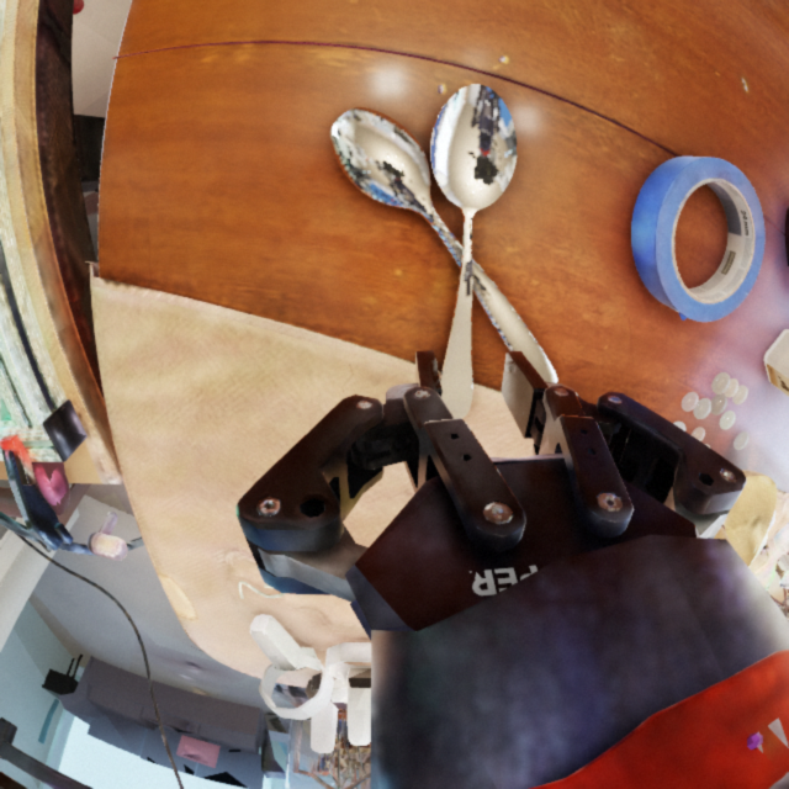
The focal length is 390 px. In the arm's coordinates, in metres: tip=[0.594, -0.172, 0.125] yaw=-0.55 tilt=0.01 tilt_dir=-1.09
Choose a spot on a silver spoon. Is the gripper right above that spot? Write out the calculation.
Silver spoon: pixel (385, 144)
Where the gripper would land: (446, 321)
Offset right in the picture ≈ -0.034 m
Offset up in the picture ≈ 0.100 m
Picture right, in the arm's axes = (cos(yaw), sin(yaw)) = (cos(-0.55), sin(-0.55)) = (0.853, -0.523)
Picture up, in the arm's axes = (-sin(yaw), cos(yaw)) = (0.523, 0.853)
Move = offset right · picture right + offset up · picture up = -0.034 · (0.853, -0.523) + 0.100 · (0.523, 0.853) = (0.023, 0.103) m
Goal = tip + move = (0.594, -0.172) + (0.023, 0.103) = (0.617, -0.069) m
Length of the move = √(0.023² + 0.103²) = 0.106 m
Lined up (within 0.02 m)? 0.106 ≥ 0.02, so no
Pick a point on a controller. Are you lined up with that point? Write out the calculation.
Controller: pixel (271, 645)
Where the gripper would land: (446, 321)
Offset right in the picture ≈ -0.173 m
Offset up in the picture ≈ -0.344 m
Picture right, in the arm's axes = (cos(yaw), sin(yaw)) = (cos(-0.55), sin(-0.55)) = (0.853, -0.523)
Picture up, in the arm's axes = (-sin(yaw), cos(yaw)) = (0.523, 0.853)
Move = offset right · picture right + offset up · picture up = -0.173 · (0.853, -0.523) + (-0.344) · (0.523, 0.853) = (-0.327, -0.203) m
Goal = tip + move = (0.594, -0.172) + (-0.327, -0.203) = (0.267, -0.375) m
Length of the move = √((-0.327)² + (-0.203)²) = 0.385 m
Lined up (within 0.02 m)? 0.385 ≥ 0.02, so no
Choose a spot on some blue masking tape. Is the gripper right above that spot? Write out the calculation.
Blue masking tape: pixel (656, 234)
Where the gripper would land: (446, 321)
Offset right in the picture ≈ 0.115 m
Offset up in the picture ≈ 0.066 m
Picture right, in the arm's axes = (cos(yaw), sin(yaw)) = (cos(-0.55), sin(-0.55)) = (0.853, -0.523)
Picture up, in the arm's axes = (-sin(yaw), cos(yaw)) = (0.523, 0.853)
Move = offset right · picture right + offset up · picture up = 0.115 · (0.853, -0.523) + 0.066 · (0.523, 0.853) = (0.133, -0.004) m
Goal = tip + move = (0.594, -0.172) + (0.133, -0.004) = (0.727, -0.176) m
Length of the move = √(0.133² + (-0.004)²) = 0.133 m
Lined up (within 0.02 m)? 0.133 ≥ 0.02, so no
